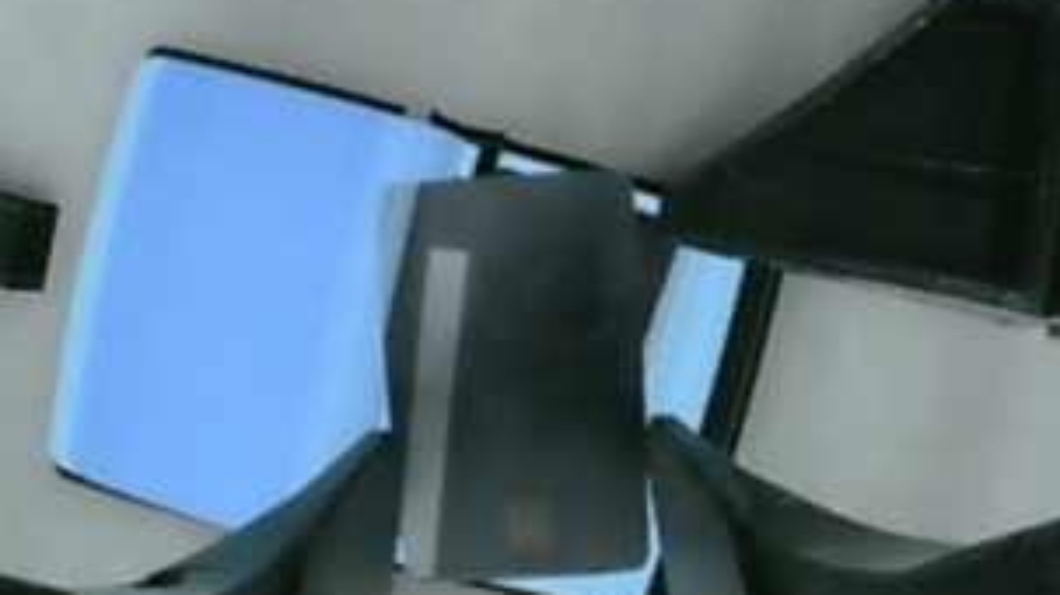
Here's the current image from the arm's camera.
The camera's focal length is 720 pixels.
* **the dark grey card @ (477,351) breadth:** 5.4 centimeters.
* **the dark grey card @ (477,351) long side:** 8.5 centimeters.
